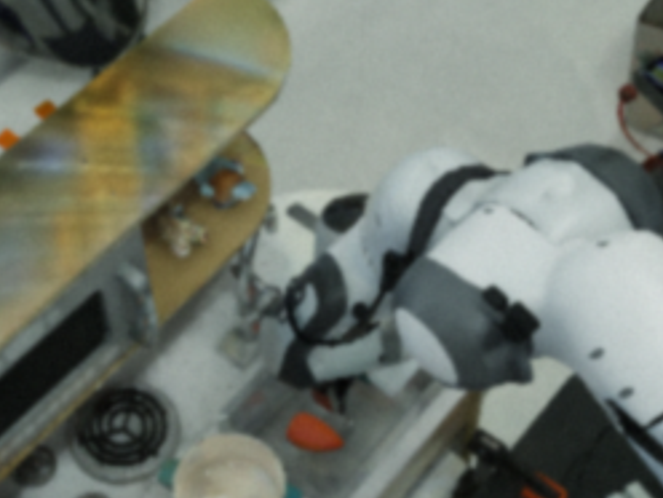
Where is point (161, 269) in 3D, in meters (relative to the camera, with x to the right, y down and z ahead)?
(-0.182, 0.022, 1.333)

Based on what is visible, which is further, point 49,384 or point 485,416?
point 485,416

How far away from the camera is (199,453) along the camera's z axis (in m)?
1.406

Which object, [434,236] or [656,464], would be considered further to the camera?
[434,236]

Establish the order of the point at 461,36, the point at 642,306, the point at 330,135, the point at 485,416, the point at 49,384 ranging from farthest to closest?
the point at 461,36, the point at 330,135, the point at 485,416, the point at 49,384, the point at 642,306

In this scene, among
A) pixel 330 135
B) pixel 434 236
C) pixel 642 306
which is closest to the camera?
pixel 642 306

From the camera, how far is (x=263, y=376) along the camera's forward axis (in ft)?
5.047

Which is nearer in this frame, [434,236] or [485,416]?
[434,236]

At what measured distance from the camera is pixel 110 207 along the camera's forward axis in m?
1.157

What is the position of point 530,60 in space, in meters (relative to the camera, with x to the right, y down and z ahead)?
(0.416, -0.398, 2.687)

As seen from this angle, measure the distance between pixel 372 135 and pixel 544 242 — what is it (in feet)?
5.539

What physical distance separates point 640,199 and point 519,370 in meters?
0.151

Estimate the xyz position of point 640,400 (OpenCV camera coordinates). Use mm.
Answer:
(190, 93, 805)

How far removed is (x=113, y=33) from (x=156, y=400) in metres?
1.335

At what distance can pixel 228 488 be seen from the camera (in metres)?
1.424

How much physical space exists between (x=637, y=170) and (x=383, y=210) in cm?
19.2

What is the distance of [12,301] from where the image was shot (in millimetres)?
1091

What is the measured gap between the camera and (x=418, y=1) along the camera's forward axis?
2.800 metres

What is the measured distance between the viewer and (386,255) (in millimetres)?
983

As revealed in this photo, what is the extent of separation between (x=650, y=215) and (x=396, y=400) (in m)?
0.732

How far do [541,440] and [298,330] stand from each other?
31.9 cm

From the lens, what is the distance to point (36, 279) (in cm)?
110.6

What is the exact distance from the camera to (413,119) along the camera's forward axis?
2581mm
